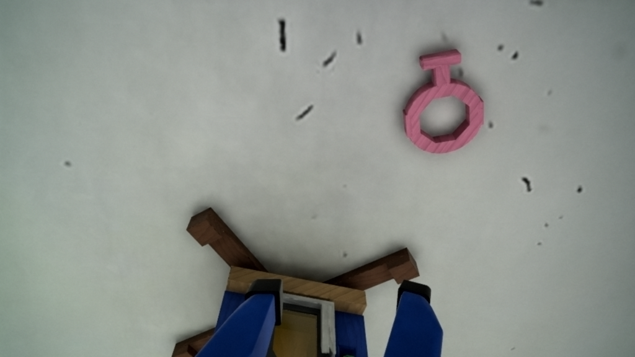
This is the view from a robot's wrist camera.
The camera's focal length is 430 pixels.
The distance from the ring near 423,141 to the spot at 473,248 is 8.6 cm.
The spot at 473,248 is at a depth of 25.4 cm.
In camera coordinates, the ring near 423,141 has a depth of 20.8 cm.
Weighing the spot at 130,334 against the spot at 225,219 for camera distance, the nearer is the spot at 225,219.
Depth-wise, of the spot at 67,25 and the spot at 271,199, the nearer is the spot at 67,25.
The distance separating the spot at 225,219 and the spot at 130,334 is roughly 12.6 cm.
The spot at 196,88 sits 20.2 cm from the camera.
